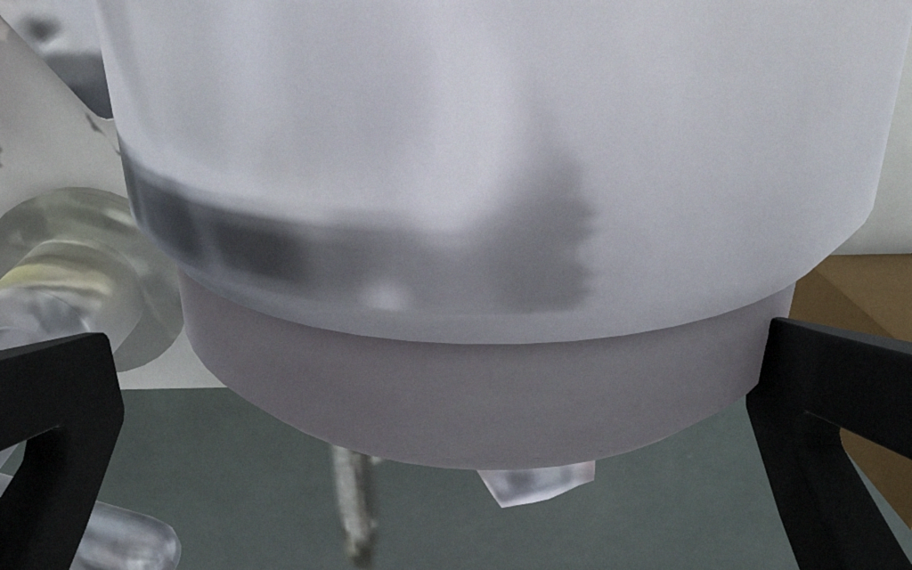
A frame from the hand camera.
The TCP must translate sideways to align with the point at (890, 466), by 16 centimetres to the right.
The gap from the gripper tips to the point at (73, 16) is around 24 centimetres.
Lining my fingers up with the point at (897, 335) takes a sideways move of 16 centimetres to the right.
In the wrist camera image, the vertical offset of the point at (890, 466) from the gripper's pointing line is 12 centimetres down.
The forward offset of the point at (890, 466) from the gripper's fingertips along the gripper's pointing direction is 13 centimetres.
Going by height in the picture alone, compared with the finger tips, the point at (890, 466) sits lower.
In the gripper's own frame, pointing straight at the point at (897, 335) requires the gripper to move down.
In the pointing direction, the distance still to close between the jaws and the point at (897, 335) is 15 centimetres.
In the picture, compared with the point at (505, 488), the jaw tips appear higher.
